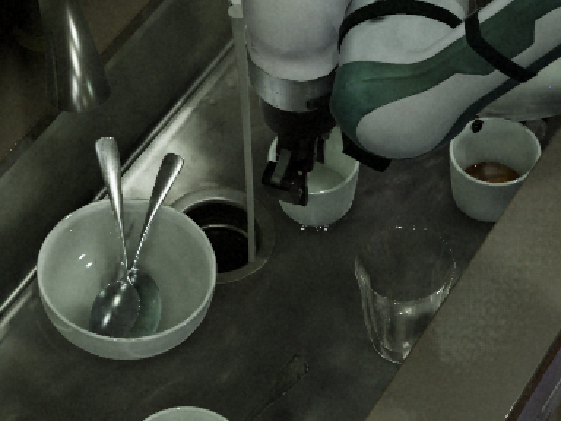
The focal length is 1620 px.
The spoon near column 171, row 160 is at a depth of 154 centimetres.
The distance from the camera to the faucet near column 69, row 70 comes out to 124 centimetres.
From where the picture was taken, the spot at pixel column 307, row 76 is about 130 centimetres away.
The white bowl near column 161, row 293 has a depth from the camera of 149 centimetres.
